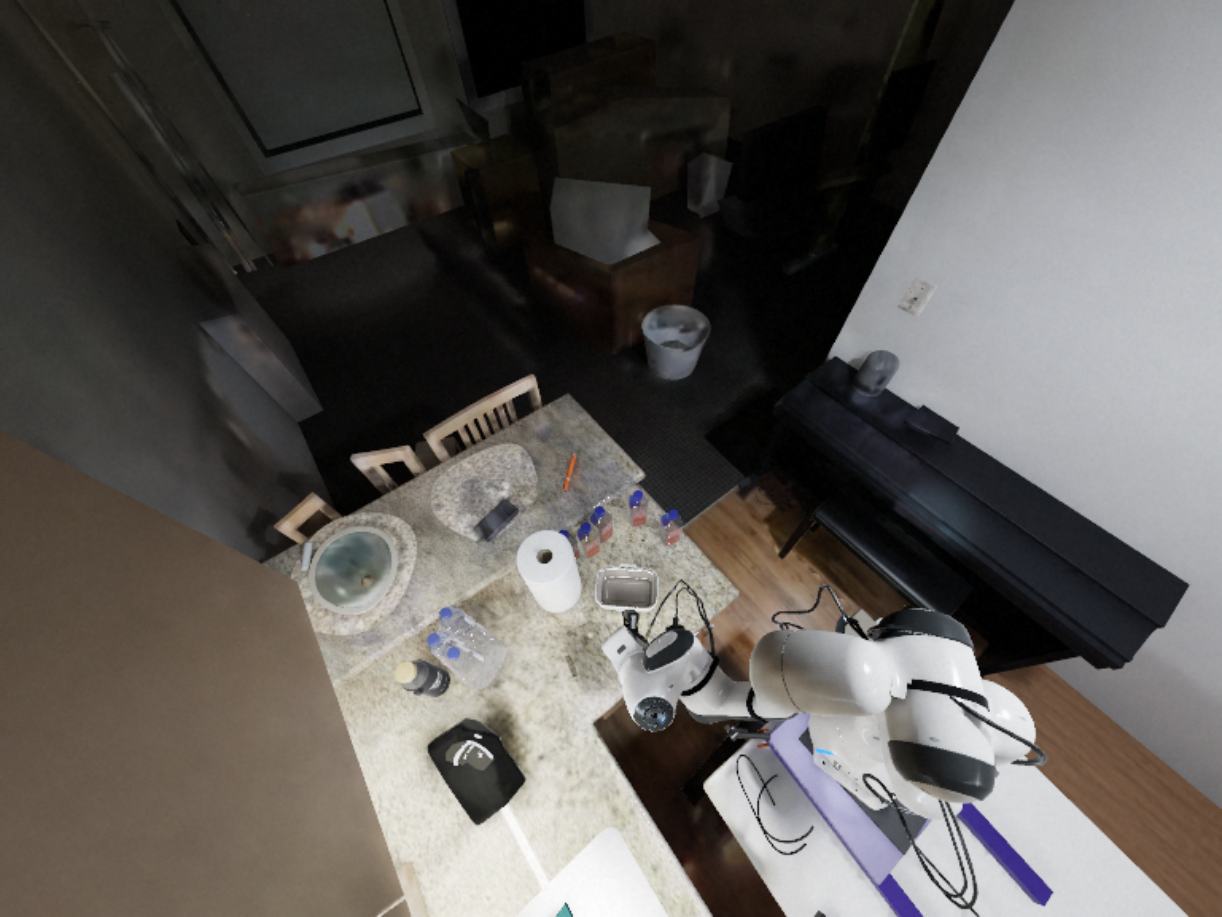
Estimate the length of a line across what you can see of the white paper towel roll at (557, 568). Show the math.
True size: about 13.8 cm
Edge pixels: (525, 579), (575, 563)
Size in the image = sqrt((575 - 525)^2 + (579 - 563)^2) = 52 px
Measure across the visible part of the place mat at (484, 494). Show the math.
True size: about 34.6 cm
Edge pixels: (439, 520), (534, 467)
Size in the image = sqrt((534 - 439)^2 + (520 - 467)^2) = 109 px
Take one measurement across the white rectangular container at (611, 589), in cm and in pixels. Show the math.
True size: about 19.1 cm
Edge pixels: (595, 587), (657, 587)
Size in the image = 657 - 595 = 62 px
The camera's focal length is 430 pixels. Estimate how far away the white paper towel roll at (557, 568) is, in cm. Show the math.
Distance = focal length * true size / size in the image = 430 * 13.8 / 52 = 114.1 cm
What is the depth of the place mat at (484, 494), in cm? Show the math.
Distance = focal length * true size / size in the image = 430 * 34.6 / 109 = 136.5 cm
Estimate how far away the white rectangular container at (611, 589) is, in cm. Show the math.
Distance = focal length * true size / size in the image = 430 * 19.1 / 62 = 132.5 cm
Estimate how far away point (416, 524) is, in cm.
136.5
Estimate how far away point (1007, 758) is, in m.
0.54
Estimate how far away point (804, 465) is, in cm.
251.6
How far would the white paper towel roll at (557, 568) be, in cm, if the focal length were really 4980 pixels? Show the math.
Distance = focal length * true size / size in the image = 4980 * 13.8 / 52 = 1321.6 cm
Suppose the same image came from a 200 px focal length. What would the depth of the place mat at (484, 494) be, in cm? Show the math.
Distance = focal length * true size / size in the image = 200 * 34.6 / 109 = 63.5 cm
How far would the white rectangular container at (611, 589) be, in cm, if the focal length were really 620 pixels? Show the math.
Distance = focal length * true size / size in the image = 620 * 19.1 / 62 = 191.0 cm
